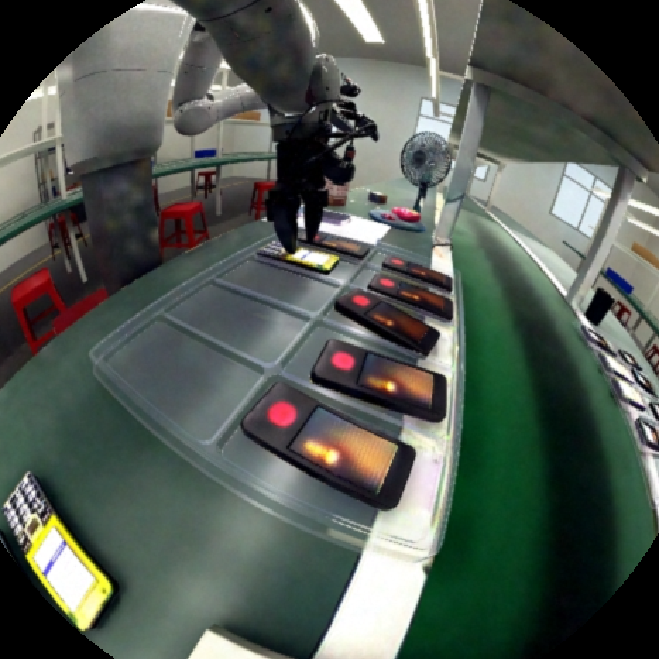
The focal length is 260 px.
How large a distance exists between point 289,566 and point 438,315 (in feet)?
1.074

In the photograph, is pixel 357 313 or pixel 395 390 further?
pixel 357 313

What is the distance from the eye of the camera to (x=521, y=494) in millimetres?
166

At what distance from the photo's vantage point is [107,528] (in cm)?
9.8

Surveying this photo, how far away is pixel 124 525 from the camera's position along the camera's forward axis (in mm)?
105

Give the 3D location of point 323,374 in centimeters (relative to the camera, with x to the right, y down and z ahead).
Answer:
(-0.5, 3.9, 22.5)

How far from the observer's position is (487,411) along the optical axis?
24.3 cm

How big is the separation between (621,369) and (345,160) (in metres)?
0.701

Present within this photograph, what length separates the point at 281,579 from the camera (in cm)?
10.8

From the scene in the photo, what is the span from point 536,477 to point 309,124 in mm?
479

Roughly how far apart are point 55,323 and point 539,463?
1.296 metres

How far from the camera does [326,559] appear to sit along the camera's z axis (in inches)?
4.80

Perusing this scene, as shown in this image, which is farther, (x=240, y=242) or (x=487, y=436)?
(x=240, y=242)

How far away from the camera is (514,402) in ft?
0.841

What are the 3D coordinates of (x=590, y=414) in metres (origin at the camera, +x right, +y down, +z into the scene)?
(0.403, 0.125, 0.249)

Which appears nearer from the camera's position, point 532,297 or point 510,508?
point 510,508

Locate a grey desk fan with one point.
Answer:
(419, 154)

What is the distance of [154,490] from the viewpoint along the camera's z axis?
133 millimetres
